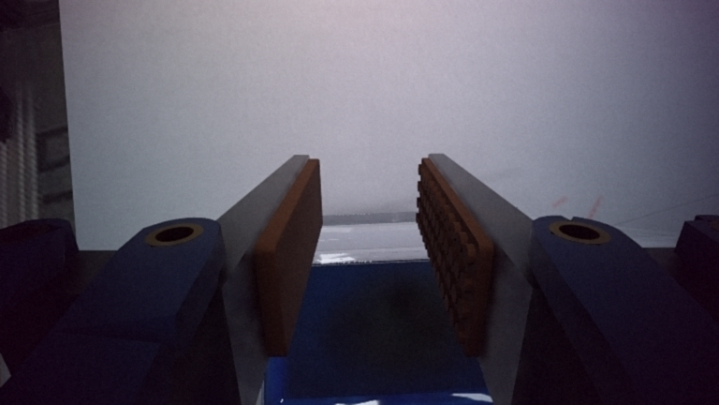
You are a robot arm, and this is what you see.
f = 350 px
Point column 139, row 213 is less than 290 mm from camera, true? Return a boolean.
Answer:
True
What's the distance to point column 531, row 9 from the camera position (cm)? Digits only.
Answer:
23.4
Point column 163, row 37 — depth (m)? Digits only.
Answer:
0.232
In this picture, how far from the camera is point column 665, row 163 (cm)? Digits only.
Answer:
20.4
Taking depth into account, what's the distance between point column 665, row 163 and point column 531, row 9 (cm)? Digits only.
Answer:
12.6
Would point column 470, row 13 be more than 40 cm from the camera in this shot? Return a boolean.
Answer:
False
